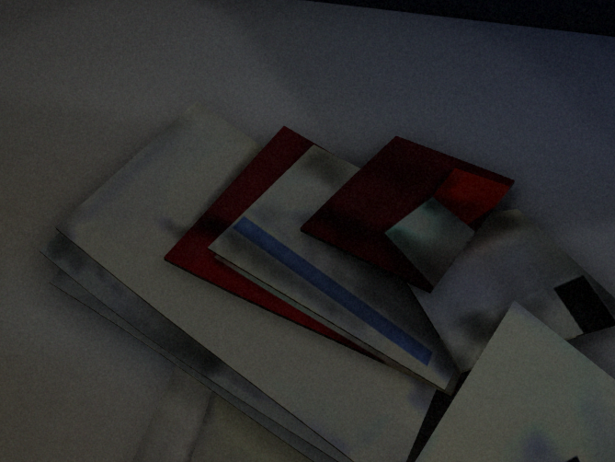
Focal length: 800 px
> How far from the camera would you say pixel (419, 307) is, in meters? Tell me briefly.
Pixel (419, 307) sits about 0.200 metres away.
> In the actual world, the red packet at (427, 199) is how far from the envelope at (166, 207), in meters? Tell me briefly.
The distance is about 0.072 metres.
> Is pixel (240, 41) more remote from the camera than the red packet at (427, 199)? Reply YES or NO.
YES
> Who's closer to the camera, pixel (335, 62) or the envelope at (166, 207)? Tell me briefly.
The envelope at (166, 207), I think.
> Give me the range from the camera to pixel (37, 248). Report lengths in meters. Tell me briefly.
Looks like 0.227 metres.
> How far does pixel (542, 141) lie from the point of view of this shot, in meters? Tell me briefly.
Roughly 0.237 metres.
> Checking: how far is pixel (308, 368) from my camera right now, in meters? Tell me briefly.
Pixel (308, 368) sits about 0.192 metres away.
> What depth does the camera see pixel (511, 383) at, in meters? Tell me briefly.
Around 0.185 metres.
